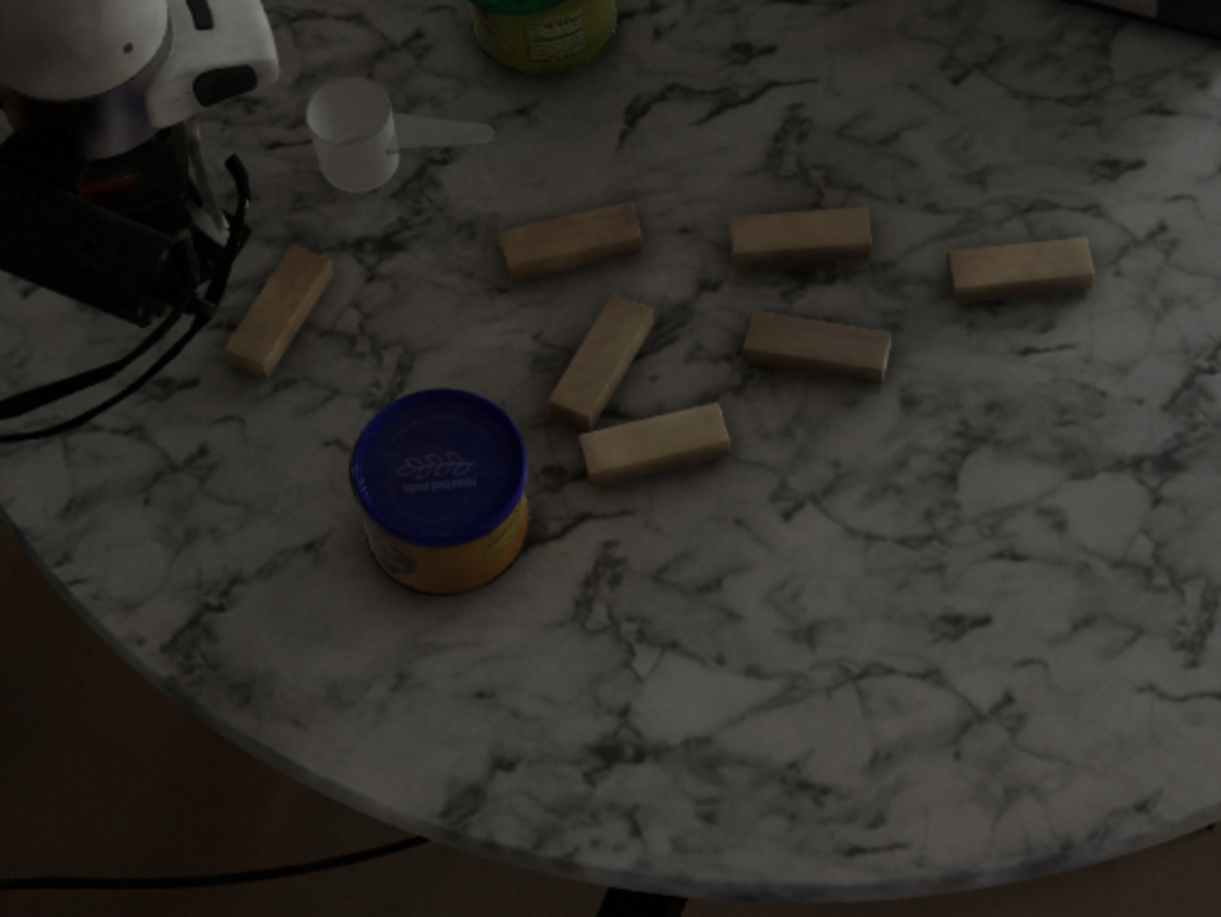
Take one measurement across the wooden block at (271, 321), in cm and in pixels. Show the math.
Physical span ≈ 7.8 cm
Opposite edges: (242, 368), (316, 252)
Apparent span = √((316 − 242)² + (368 − 252)²) = 138 px
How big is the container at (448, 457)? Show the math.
Physical span ≈ 8.7 cm
Opposite edges: (351, 468), (526, 468)
Apparent span = 526 − 351 = 175 px
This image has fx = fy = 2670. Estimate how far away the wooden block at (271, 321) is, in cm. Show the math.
Depth = focal length × physical span ÷ apparent span = 2670 × 7.8 ÷ 138 = 150.9 cm
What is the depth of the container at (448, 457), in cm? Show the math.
Depth = focal length × physical span ÷ apparent span = 2670 × 8.7 ÷ 175 = 132.7 cm
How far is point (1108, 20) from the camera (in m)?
1.532
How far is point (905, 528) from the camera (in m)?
1.369
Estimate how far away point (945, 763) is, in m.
1.301
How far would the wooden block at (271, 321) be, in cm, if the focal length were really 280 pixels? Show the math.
Depth = focal length × physical span ÷ apparent span = 280 × 7.8 ÷ 138 = 15.8 cm
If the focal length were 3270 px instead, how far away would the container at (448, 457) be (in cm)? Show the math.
Depth = focal length × physical span ÷ apparent span = 3270 × 8.7 ÷ 175 = 162.6 cm
